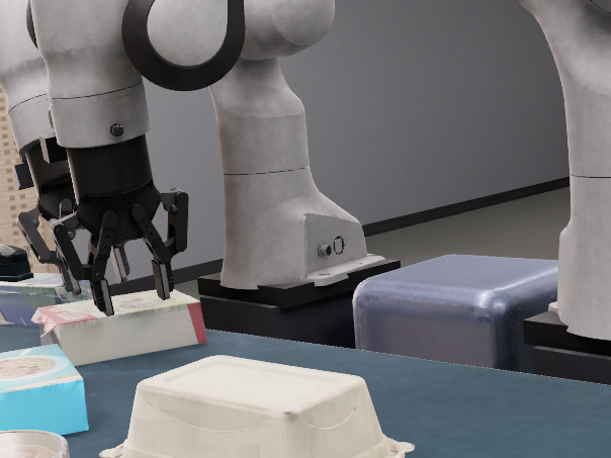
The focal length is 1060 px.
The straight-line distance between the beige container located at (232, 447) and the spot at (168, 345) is 43 cm.
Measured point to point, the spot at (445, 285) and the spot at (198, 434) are 54 cm apart.
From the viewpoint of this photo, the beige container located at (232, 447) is 65 cm away.
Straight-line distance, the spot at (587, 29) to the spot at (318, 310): 51 cm.
